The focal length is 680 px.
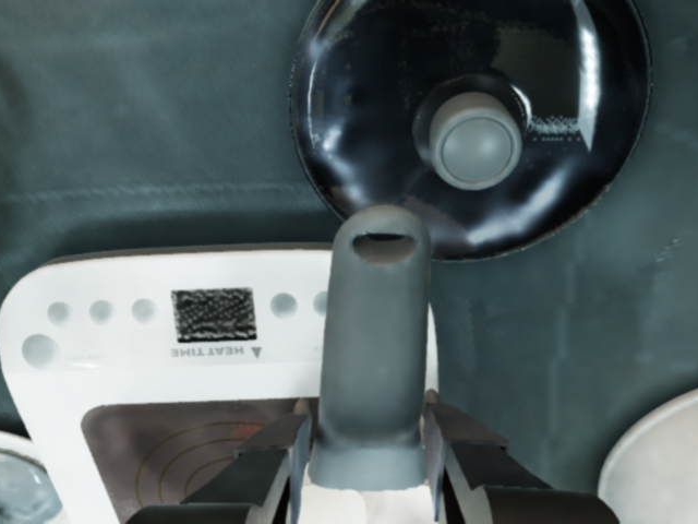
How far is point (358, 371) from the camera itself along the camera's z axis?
0.136 m

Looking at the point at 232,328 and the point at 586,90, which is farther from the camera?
the point at 232,328

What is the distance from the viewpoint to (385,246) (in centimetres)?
13.3

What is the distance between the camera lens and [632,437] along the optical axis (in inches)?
11.48

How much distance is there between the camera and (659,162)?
0.743 feet

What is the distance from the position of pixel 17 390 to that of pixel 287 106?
140mm

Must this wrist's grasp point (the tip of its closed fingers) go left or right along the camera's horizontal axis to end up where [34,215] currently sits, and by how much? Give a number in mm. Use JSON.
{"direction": "left", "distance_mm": 116}

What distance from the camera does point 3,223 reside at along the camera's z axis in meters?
0.245

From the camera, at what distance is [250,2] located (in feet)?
0.657

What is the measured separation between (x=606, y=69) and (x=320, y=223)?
0.106 m

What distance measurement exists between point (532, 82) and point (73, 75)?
0.461 feet

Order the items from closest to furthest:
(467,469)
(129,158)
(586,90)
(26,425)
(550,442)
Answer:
(467,469)
(586,90)
(129,158)
(26,425)
(550,442)

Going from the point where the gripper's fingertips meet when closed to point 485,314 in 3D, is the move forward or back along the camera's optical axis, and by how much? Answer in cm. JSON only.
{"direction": "forward", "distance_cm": 8.5}

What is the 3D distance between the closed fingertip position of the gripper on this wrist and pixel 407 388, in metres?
0.045

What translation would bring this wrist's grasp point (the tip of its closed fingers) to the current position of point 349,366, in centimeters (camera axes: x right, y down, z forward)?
(-0.5, -1.9, -4.4)

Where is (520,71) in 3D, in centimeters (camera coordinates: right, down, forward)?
(5.0, -5.5, 19.7)

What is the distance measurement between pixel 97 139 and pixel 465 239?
12.7 centimetres

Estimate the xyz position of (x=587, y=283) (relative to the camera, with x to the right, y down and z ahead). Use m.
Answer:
(0.090, 0.008, 0.255)

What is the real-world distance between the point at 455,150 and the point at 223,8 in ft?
0.264

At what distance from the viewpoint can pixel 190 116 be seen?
0.221m

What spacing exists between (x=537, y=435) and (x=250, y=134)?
184mm

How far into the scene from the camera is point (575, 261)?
9.83 inches

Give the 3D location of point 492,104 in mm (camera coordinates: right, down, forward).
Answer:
(40, -44, 189)

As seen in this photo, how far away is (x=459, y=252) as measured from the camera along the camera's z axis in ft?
0.767

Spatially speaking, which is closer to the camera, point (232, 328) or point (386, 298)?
point (386, 298)

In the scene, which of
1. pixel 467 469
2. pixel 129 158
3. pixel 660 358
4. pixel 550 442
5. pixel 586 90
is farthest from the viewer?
pixel 550 442
